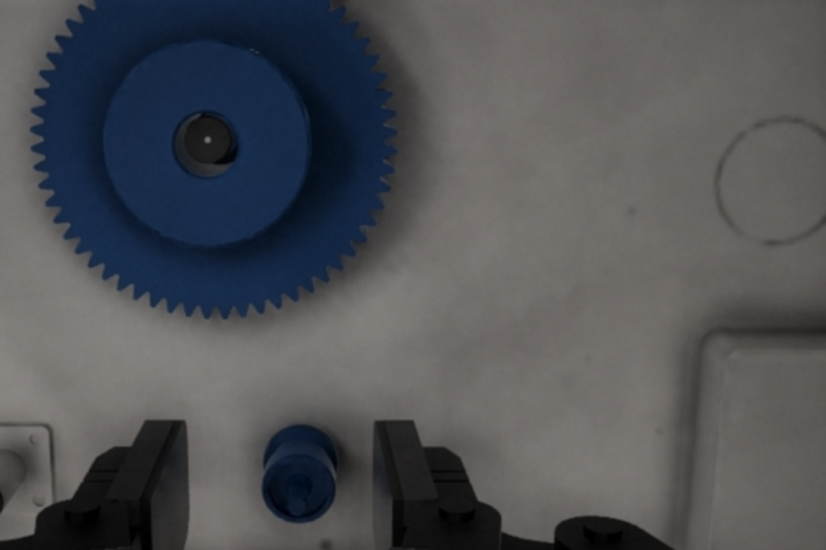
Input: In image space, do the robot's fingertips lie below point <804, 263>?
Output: Yes
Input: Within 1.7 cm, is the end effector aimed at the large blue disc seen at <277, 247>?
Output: No
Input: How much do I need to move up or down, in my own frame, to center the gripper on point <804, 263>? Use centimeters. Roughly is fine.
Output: up 4
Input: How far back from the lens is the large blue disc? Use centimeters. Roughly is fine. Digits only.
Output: 18
